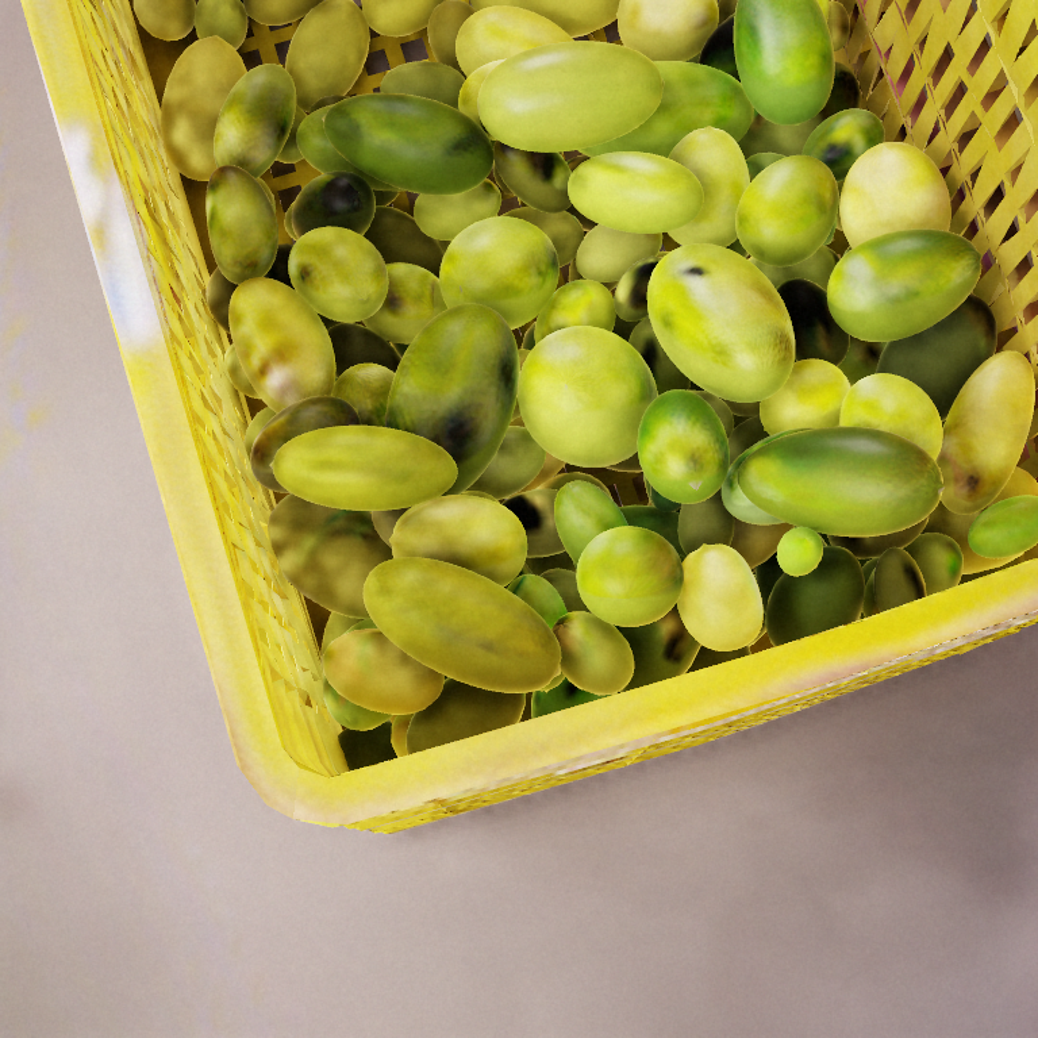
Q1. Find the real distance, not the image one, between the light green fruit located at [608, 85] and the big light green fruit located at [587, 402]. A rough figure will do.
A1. 0.14 metres.

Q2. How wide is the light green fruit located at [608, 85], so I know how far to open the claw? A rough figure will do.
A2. 0.04 metres.

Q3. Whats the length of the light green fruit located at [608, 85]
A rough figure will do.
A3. 0.08 metres.

